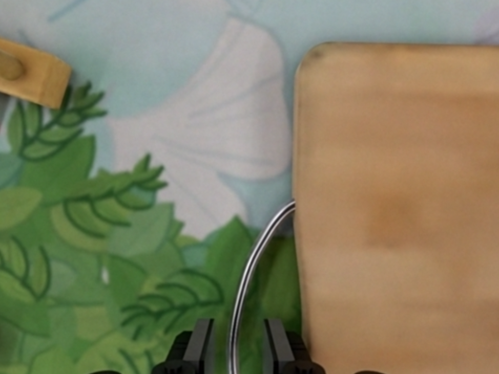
fingertip plane to pixel (203, 150)	1.8 cm
TCP approach distance pixel (124, 313)	1.7 cm
gripper-frame in-plane gripper move to pixel (124, 313)	Left: 4.9 cm and up: 0.8 cm
